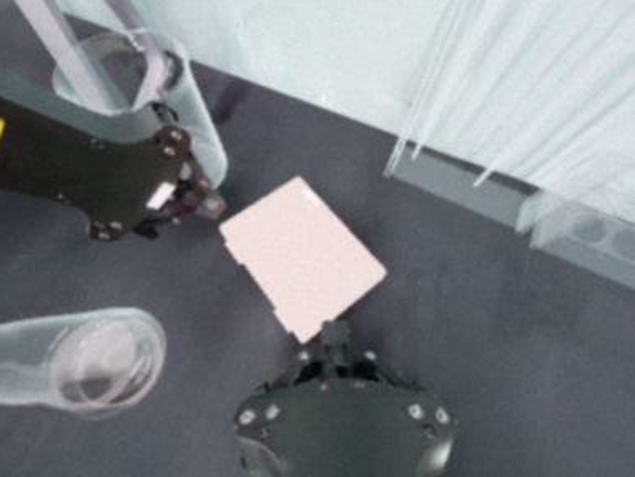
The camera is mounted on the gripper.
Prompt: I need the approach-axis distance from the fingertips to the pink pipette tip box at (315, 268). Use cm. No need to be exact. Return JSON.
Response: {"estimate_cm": 4}

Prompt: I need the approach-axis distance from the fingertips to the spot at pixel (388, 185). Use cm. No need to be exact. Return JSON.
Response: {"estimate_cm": 17}

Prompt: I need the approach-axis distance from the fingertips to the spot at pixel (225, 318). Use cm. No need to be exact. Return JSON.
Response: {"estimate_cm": 6}

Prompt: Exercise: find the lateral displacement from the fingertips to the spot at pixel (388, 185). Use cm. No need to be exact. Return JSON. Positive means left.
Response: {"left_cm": -7}

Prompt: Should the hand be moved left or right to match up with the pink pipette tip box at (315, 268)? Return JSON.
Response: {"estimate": "left"}

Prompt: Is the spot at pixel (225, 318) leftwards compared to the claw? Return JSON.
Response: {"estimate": true}

